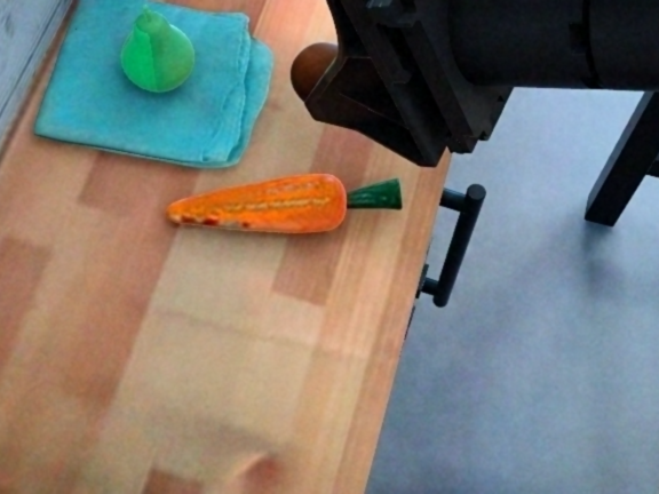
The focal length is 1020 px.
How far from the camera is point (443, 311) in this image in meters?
1.122

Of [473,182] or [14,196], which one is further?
[473,182]

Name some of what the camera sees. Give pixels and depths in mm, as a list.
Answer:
- orange carrot (319, 209): 543 mm
- green pear (149, 61): 565 mm

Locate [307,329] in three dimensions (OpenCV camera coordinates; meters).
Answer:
(-0.012, 0.044, 0.542)

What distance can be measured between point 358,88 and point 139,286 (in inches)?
7.00

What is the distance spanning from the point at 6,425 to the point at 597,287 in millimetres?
778

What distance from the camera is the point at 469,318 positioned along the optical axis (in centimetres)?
111.9

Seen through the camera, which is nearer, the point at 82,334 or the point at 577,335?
the point at 82,334

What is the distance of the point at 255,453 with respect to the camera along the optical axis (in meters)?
0.513

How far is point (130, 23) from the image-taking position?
0.613m

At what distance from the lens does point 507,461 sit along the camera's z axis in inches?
41.42

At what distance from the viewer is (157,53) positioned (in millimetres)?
562

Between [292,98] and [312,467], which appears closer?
[312,467]

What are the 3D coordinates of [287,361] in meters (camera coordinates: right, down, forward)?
(-0.022, 0.060, 0.534)

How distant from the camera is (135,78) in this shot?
0.574m

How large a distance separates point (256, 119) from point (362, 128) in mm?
142

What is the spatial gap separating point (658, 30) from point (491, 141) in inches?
34.75

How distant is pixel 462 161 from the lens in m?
1.205
